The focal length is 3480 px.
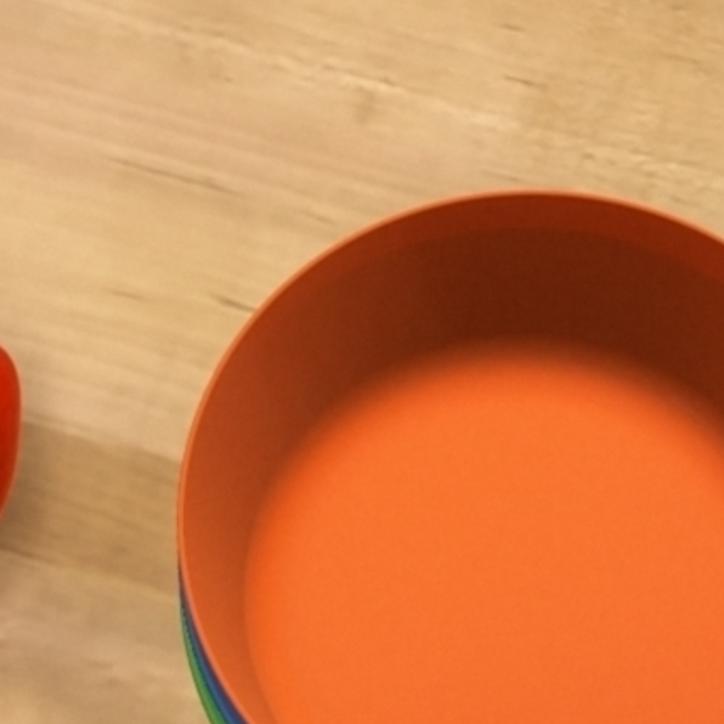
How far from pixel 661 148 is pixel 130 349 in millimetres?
113

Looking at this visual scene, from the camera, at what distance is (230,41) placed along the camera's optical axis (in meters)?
0.69

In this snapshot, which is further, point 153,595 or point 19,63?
point 19,63

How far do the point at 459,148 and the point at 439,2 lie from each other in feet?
0.11

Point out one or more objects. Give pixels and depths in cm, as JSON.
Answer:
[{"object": "orange bowl", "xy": [439, 627], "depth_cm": 60.1}]

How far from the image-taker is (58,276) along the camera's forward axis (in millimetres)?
668

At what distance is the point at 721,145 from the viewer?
684 mm

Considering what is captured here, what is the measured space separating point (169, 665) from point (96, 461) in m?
0.04

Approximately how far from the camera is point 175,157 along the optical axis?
2.229 feet

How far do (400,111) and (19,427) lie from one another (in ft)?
0.36

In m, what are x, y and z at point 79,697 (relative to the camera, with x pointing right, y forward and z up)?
(-0.051, 0.632, -0.061)

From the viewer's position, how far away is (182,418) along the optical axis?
0.66 m

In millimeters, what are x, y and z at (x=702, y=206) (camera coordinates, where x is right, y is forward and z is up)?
(67, 679, 30)

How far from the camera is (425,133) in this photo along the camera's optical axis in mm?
683

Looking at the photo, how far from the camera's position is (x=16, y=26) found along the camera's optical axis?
2.266 feet

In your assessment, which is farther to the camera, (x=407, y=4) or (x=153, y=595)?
(x=407, y=4)

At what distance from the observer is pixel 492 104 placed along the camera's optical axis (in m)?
0.69
